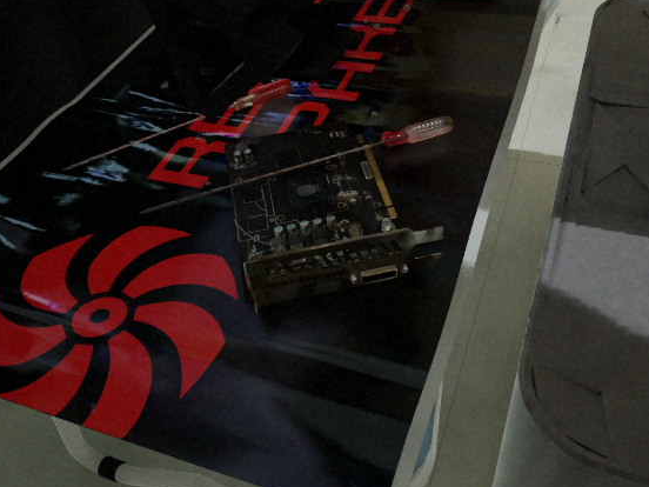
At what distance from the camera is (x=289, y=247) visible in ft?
1.38

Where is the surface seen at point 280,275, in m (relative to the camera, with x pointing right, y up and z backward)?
(-0.027, -0.020, -0.378)

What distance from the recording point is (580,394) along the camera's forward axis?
323 millimetres

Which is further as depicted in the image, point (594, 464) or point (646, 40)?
point (646, 40)

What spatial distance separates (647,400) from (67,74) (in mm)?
649

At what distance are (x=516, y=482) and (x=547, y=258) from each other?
0.452ft

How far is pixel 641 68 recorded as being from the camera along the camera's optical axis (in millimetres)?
515

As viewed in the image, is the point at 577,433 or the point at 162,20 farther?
the point at 577,433

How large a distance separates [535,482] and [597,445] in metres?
0.06

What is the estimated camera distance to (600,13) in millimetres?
580

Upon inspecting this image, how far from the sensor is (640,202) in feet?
1.36

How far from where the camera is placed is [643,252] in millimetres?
383

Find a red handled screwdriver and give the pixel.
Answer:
(266, 95)

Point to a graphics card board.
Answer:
(289, 261)

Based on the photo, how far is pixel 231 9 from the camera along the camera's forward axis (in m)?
0.23

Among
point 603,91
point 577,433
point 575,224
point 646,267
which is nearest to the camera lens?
point 577,433

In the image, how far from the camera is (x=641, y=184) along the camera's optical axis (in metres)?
0.42

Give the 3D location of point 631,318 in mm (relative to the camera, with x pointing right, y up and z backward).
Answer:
(174, -42, -350)

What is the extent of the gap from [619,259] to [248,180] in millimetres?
259

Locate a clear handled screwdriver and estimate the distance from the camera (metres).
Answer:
[409,137], 0.483 metres
